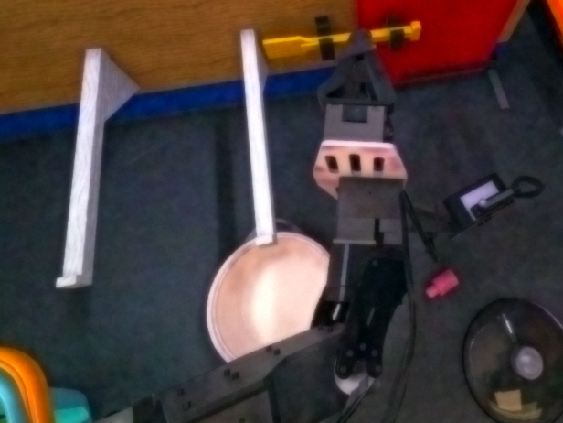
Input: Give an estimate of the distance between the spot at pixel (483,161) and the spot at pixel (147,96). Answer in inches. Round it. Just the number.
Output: 15
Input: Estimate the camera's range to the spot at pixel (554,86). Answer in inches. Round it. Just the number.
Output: 16
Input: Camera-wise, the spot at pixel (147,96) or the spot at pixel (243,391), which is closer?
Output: spot at pixel (243,391)
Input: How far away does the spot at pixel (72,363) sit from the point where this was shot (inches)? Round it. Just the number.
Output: 19
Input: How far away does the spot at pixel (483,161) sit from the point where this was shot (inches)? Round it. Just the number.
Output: 16
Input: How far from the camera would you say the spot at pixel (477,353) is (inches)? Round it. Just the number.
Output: 15
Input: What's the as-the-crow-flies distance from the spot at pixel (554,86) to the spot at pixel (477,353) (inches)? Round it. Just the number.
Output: 13
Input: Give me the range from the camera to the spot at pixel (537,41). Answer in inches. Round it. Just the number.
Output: 17
